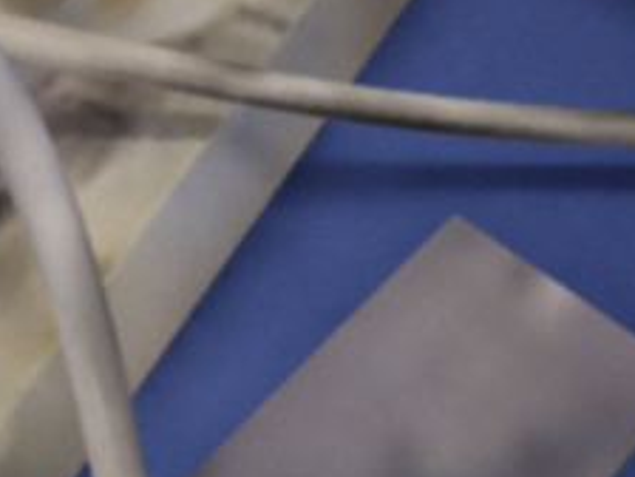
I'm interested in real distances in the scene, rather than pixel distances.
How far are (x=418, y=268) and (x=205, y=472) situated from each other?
0.136 feet

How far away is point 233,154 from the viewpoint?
0.507 ft

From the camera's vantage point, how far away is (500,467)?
0.445 ft

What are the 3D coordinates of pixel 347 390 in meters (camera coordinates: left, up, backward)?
(-0.004, -0.020, -0.145)

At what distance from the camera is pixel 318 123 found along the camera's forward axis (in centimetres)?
17.5

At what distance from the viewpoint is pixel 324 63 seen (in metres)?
0.17

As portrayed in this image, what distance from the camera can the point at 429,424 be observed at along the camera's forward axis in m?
0.14

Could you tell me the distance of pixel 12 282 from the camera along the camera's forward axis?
0.14m

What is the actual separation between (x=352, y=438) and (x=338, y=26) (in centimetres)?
6.6

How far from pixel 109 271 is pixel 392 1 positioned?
0.07m

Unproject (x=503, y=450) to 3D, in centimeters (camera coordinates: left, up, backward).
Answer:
(-2.3, -2.6, -13.7)

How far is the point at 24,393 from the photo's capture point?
129mm

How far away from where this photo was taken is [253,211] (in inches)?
6.51
